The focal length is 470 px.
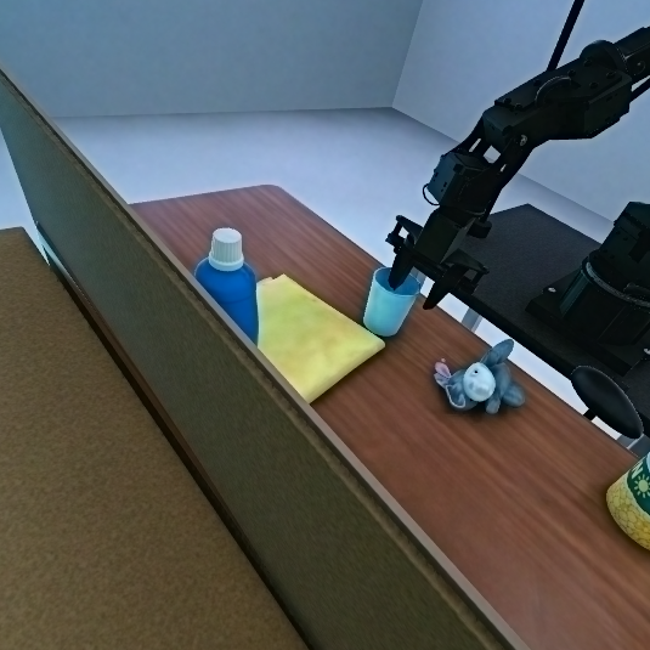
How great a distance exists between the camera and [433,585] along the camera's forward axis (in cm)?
14.7

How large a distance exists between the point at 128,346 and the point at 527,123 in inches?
14.15

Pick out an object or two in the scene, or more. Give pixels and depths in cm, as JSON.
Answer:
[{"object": "grey plush toy", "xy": [490, 371], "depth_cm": 44.5}]

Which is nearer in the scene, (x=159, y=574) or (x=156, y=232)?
(x=159, y=574)

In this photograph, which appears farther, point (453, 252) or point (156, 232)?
point (156, 232)

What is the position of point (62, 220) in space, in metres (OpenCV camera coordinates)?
(-0.230, -0.091, 0.409)

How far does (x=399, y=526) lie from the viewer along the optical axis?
16.0 cm

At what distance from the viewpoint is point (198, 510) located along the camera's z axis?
33.6cm

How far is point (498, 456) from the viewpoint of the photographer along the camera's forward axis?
41.2 centimetres

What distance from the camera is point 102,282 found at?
1.231 feet

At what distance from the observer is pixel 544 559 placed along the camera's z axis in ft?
1.129

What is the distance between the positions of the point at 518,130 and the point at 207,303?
0.890 feet

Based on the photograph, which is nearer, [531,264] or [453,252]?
[453,252]

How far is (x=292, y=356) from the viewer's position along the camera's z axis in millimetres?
438

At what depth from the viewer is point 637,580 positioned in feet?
1.142

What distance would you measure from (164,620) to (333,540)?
0.519ft

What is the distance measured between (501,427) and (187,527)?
29.2cm

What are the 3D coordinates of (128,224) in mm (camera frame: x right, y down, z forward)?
(-112, -57, 267)
